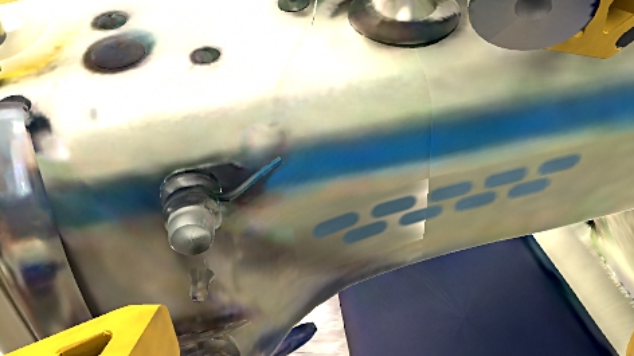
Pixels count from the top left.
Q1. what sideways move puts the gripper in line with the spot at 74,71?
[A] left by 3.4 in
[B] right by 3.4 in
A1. [A] left by 3.4 in

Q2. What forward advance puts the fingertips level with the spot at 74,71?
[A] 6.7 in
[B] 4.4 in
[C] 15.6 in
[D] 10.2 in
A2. [B] 4.4 in

